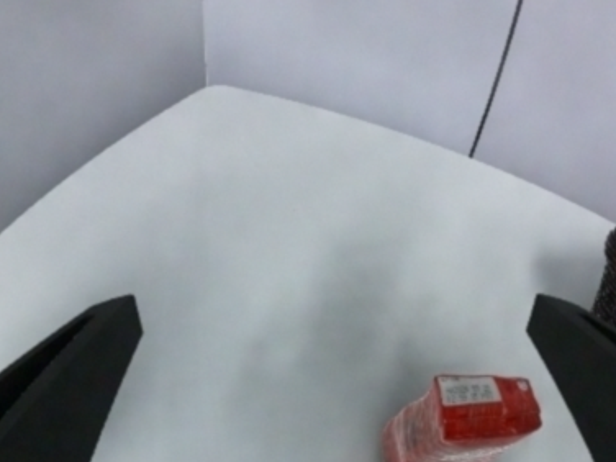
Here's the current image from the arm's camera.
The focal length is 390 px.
1. Where is the spot at (444, 208) left-right relative to the gripper fingers, and how far (m)?
right by 0.123 meters
2. how far sideways is the spot at (203, 326) from the tool tip
Measure in m.
left by 0.077 meters
3. How far forward until the jaws are level with the spot at (544, 233) (m)?
0.263 meters
4. Is the spot at (444, 208) beyond where the jaws end up after a 0.6 meters advance along their pointing direction?
no
5. How far ahead of the fingertips, along the approach axis, is the spot at (203, 326) (m)?
0.149 meters
6. Which way should the end effector shift to line up with the spot at (544, 233), left or right?
right
